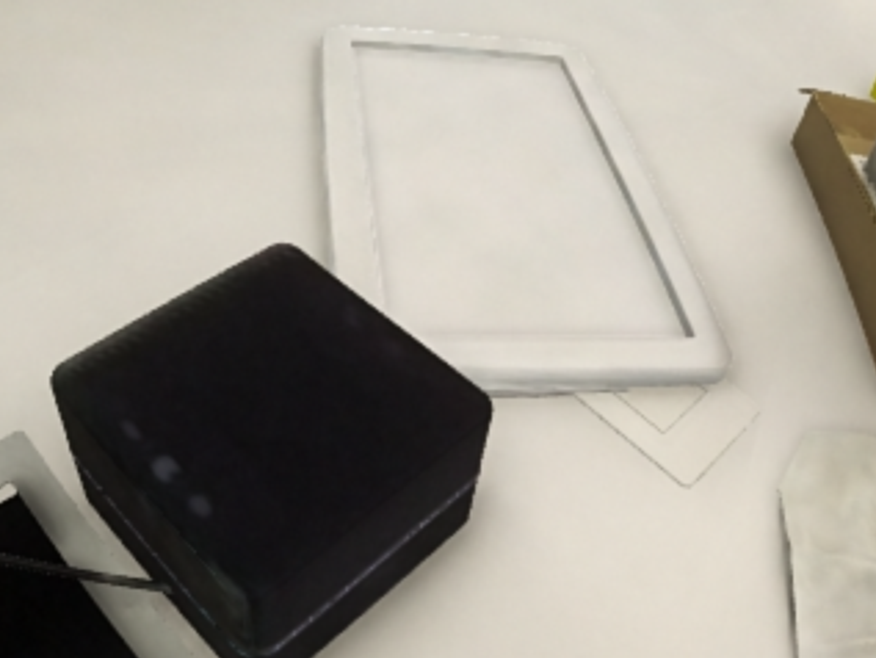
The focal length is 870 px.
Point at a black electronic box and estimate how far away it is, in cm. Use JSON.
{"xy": [247, 396], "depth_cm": 28.9}
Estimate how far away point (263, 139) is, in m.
0.516
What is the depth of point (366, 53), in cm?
59.8
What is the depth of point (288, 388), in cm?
29.5
